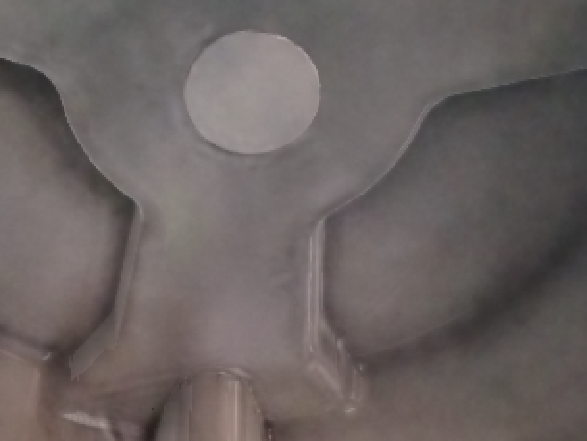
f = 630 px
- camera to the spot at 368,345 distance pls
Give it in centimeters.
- about 19.3 cm
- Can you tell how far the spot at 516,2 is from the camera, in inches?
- about 4.4 in
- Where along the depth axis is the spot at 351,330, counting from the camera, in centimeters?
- about 18.7 cm
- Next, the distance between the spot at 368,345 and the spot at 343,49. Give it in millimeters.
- about 106 mm
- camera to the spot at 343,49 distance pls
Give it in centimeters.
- about 11.4 cm
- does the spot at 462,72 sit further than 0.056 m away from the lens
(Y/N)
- Y
